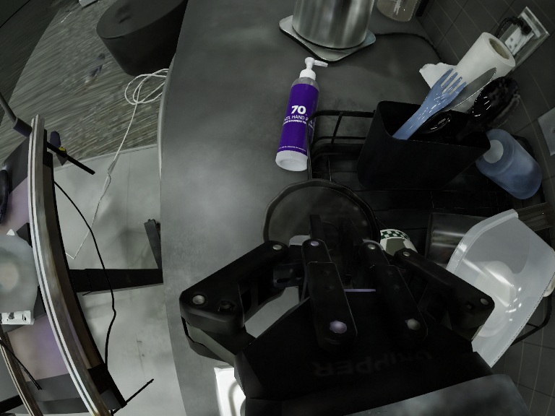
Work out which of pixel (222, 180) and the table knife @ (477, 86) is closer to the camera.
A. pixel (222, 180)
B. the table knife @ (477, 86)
B.
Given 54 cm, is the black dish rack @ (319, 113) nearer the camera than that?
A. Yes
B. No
A.
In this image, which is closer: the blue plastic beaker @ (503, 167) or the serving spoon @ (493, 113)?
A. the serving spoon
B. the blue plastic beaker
A.
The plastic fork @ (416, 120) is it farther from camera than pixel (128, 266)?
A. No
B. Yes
A.
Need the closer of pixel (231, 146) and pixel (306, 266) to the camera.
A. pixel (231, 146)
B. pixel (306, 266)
B.
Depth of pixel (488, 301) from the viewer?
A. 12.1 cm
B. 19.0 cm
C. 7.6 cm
C.
